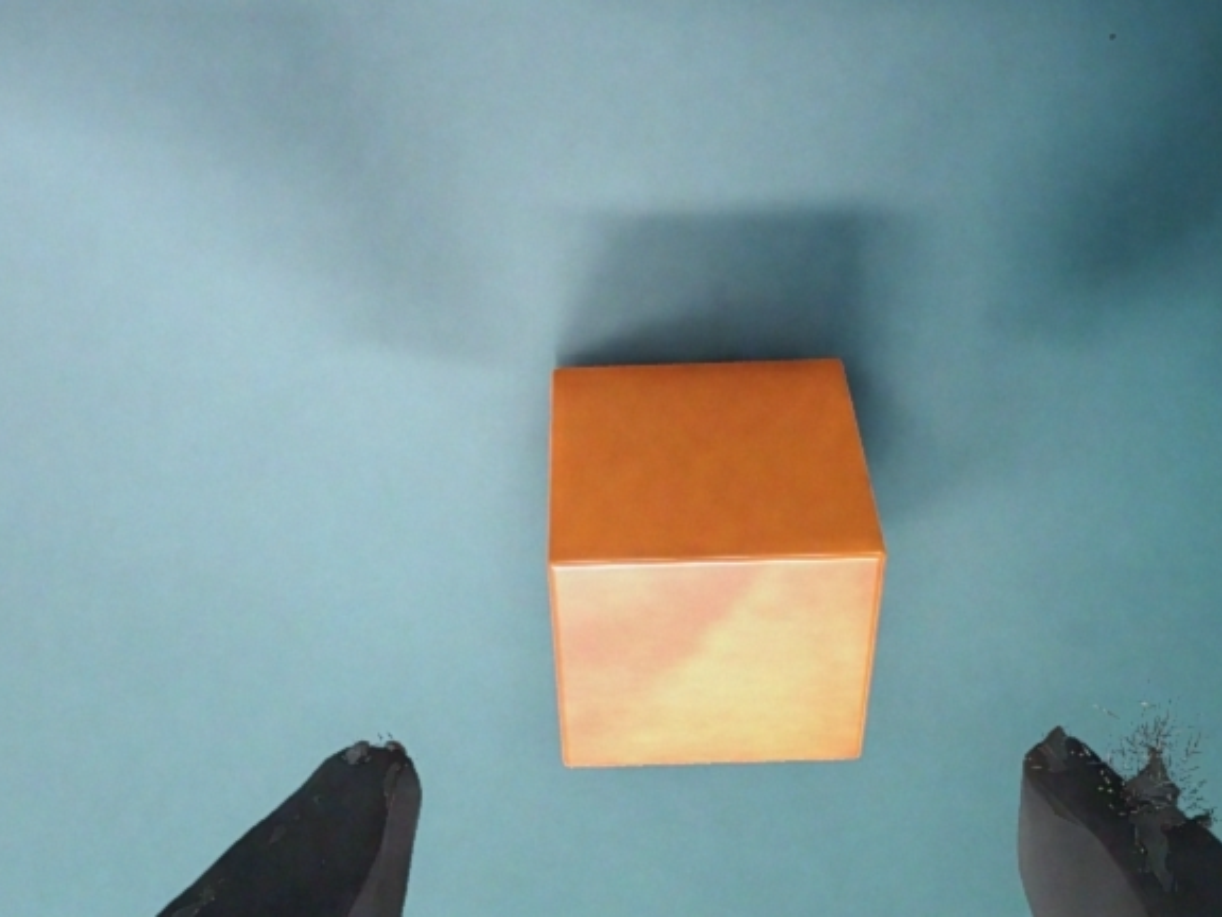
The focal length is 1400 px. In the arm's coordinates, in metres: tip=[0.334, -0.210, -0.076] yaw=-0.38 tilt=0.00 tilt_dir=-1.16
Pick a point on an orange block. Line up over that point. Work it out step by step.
Orange block: pixel (730, 654)
Spot straight below the gripper: (704, 678)
Error right in the picture ~ 0.002 m
Error up in the picture ~ 0.003 m
Picture right, in the arm's axes = (cos(yaw), sin(yaw)) = (cos(-0.38), sin(-0.38)) = (0.929, -0.371)
Picture up, in the arm's axes = (-sin(yaw), cos(yaw)) = (0.371, 0.929)
Move = error right * picture right + error up * picture up = 0.002 * (0.929, -0.371) + 0.003 * (0.371, 0.929) = (0.003, 0.002) m
Goal = tip + move = (0.334, -0.210) + (0.003, 0.002) = (0.337, -0.208) m
Length of the move = sqrt(0.003**2 + 0.002**2) = 0.004 m
Already lined up (within 0.02 m)? 0.004 < 0.02, so yes
